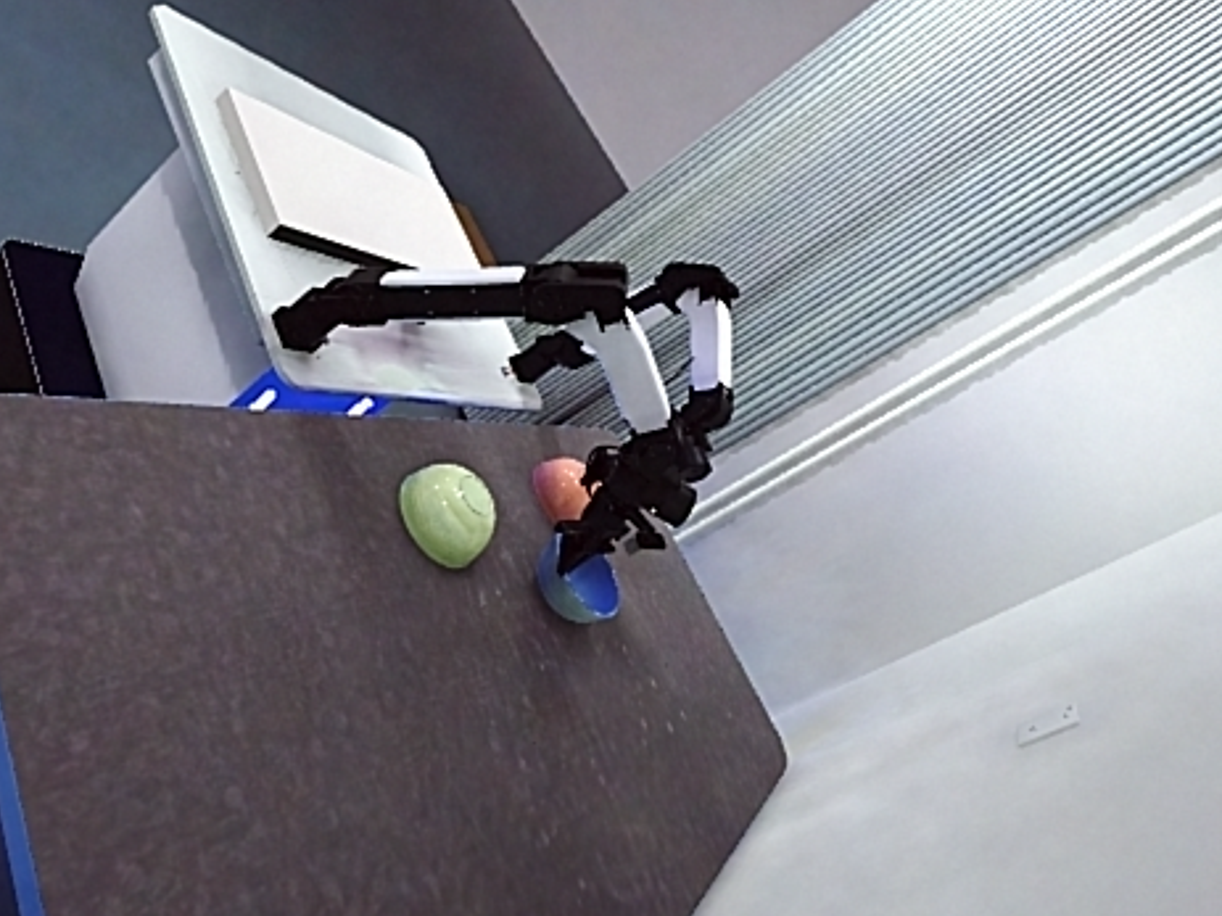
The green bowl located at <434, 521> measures 14 cm across.
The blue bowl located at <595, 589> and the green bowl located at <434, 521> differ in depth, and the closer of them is the green bowl.
